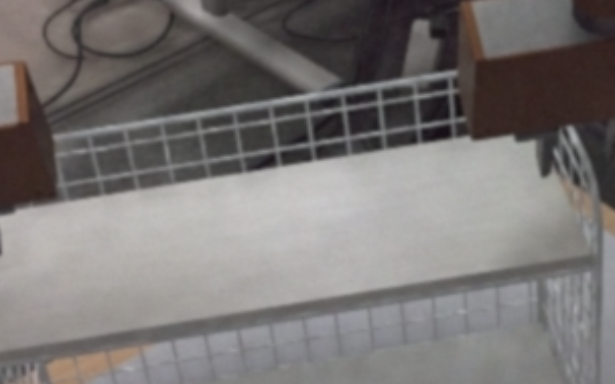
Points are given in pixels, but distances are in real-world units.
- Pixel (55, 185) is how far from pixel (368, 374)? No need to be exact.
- 36cm.
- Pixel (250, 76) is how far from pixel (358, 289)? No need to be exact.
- 169cm.
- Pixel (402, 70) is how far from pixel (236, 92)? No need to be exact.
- 28cm.
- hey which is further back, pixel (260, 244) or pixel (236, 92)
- Pixel (236, 92).
